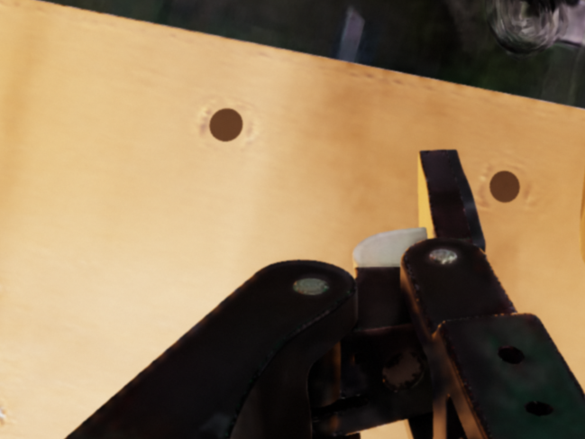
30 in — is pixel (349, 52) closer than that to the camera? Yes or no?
no
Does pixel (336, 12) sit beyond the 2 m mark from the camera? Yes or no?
no
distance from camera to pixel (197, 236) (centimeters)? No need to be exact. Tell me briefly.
The distance between the lens and pixel (197, 236) is 27 cm.
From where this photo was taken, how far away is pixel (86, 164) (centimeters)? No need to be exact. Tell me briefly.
Along the camera's viewing axis, pixel (86, 164) is 27 cm out.
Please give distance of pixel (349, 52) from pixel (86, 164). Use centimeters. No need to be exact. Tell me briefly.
distance from pixel (349, 52) to pixel (86, 164) is roughly 87 cm
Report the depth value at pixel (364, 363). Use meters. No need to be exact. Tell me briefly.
Pixel (364, 363) has a depth from the camera of 0.12 m.
